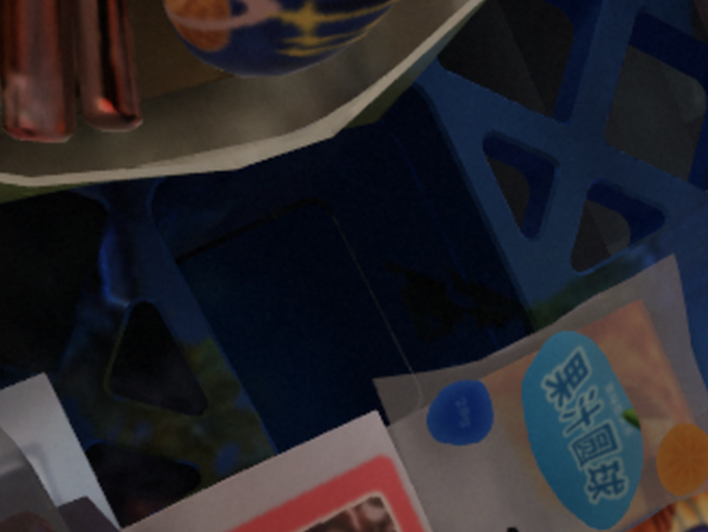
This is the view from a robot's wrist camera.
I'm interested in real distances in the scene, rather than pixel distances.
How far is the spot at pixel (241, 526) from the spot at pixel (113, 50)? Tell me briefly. Approximately 12.6 centimeters.
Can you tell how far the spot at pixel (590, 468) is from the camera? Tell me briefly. Somewhere near 23.6 centimeters.
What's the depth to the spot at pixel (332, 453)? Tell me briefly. About 21.5 centimeters from the camera.
